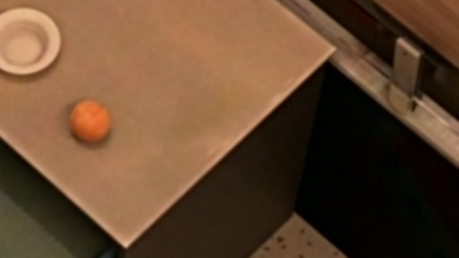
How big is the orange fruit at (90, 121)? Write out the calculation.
Physical span: about 7.9 cm
Opposite edges: (90, 101), (90, 140)
Span in the image = 140 - 101 = 39 px
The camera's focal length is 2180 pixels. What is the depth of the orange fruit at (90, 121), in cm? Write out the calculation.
Depth = focal length * physical span / span in the image = 2180 * 7.9 / 39 = 441.6 cm
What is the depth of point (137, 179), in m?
4.351
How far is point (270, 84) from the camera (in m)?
4.466
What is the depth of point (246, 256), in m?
5.092
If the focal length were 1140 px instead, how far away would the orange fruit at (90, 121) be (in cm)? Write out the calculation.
Depth = focal length * physical span / span in the image = 1140 * 7.9 / 39 = 230.9 cm
